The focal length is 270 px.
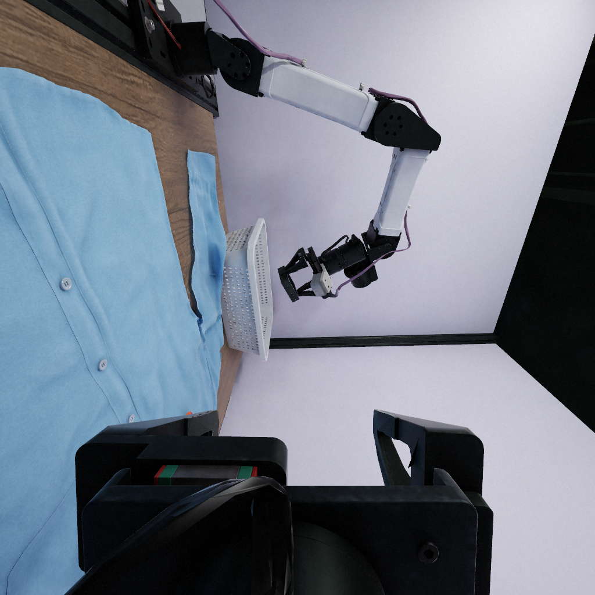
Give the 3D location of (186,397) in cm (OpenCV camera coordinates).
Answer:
(-19.4, 17.5, 47.7)

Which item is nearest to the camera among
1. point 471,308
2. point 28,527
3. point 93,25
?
point 28,527

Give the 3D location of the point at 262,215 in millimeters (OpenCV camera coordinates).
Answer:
(-107, -254, 847)

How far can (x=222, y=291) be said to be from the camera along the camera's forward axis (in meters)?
0.666

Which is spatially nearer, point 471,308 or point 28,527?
point 28,527

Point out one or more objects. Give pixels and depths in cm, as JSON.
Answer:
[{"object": "white plastic basket", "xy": [247, 236], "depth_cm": 69.3}]

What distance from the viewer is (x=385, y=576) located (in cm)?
7.1

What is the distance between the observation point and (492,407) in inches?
30.19

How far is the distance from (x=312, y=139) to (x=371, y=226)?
31.7 cm

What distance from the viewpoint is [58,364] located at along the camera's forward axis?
9.03 inches

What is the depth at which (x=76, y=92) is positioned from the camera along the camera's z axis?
25.4 centimetres

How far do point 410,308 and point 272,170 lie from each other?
66.2 cm

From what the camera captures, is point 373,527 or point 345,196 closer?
point 373,527

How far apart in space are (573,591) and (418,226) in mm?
817

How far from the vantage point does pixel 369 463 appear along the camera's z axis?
2.077 feet

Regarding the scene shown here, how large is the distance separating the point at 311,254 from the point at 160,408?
17.51 inches

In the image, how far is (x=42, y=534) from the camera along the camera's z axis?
211mm

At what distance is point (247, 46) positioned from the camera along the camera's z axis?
1.335ft
